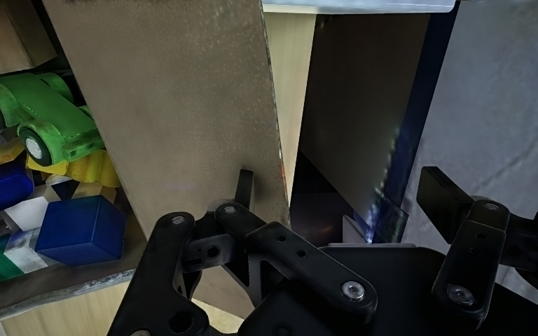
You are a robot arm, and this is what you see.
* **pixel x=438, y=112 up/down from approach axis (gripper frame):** Down 5 centimeters
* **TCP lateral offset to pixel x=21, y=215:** Left 26 centimeters
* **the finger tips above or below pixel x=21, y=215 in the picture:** Above
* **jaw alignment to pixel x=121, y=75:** Left 12 centimeters; up 5 centimeters
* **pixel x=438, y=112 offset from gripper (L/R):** Right 23 centimeters
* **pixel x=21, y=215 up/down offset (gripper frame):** Down 8 centimeters
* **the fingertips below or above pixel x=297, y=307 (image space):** Above
